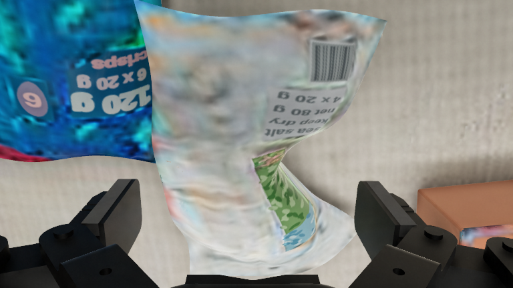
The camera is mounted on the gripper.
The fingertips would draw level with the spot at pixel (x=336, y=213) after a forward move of 74 mm.
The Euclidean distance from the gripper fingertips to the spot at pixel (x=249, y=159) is 21 mm.
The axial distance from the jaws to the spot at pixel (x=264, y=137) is 16 mm.
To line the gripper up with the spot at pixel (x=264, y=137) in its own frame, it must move 20 mm up.
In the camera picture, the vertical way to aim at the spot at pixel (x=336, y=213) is down.
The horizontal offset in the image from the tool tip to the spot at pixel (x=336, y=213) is 57 mm to the right.
